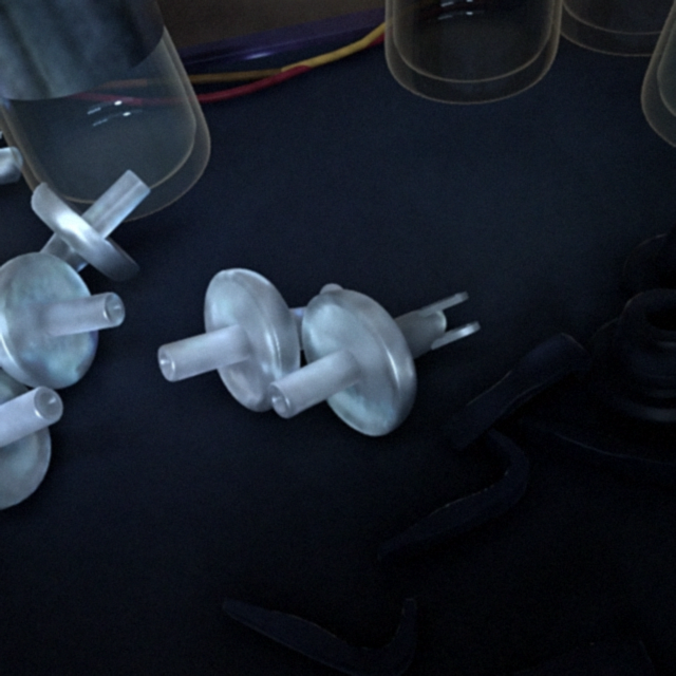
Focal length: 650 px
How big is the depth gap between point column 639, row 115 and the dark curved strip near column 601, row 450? 0.079 meters.
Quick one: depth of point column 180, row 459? 0.158 meters.
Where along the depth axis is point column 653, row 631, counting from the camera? 0.125 meters.
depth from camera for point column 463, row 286 0.182 meters.
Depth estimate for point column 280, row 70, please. 0.252 meters.
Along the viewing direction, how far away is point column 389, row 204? 0.205 meters.
